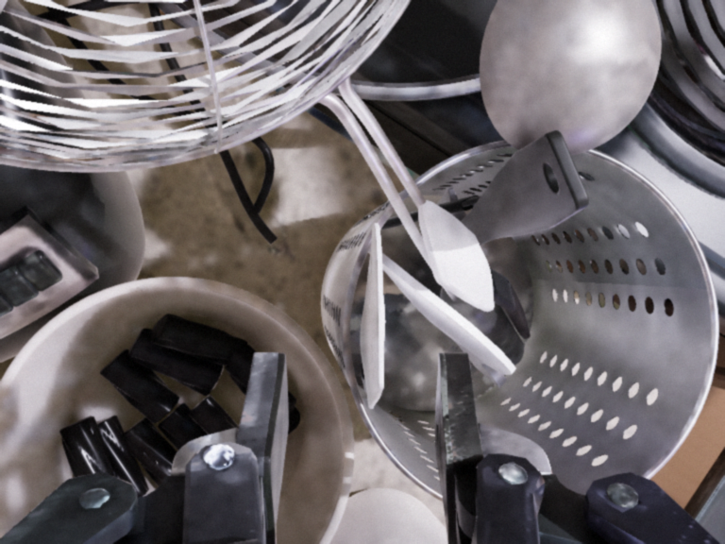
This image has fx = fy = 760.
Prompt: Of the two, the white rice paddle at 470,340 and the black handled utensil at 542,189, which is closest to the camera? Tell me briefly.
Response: The black handled utensil is closest.

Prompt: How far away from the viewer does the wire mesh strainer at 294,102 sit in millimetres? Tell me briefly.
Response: Roughly 162 mm from the viewpoint.

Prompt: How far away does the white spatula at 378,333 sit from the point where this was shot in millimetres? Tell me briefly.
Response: 173 mm, roughly.

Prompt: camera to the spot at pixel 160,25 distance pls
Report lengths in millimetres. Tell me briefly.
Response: It's about 392 mm away.

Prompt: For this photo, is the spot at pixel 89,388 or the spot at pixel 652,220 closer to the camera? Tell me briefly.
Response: Closer: the spot at pixel 652,220

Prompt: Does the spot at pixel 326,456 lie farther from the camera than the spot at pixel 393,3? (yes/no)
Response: yes

